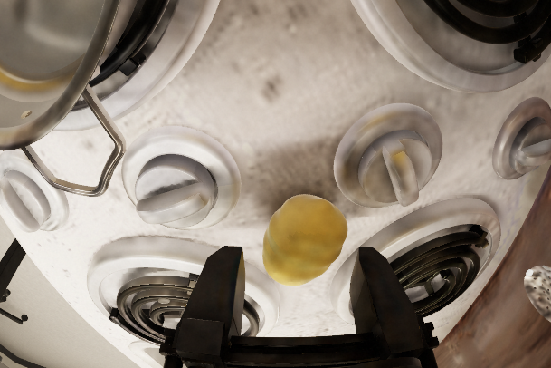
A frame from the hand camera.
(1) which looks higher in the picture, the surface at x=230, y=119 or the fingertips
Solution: The surface at x=230, y=119.
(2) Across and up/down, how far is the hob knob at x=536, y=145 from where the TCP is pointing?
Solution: 13.5 centimetres to the right; 4.6 centimetres up.
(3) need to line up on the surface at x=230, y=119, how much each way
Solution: 2.7 centimetres to the left; 5.9 centimetres up.
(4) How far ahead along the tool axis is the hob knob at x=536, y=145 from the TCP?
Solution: 2.4 centimetres.
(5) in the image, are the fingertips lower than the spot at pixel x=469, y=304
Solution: No.
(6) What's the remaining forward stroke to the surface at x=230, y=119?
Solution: 2.2 centimetres.
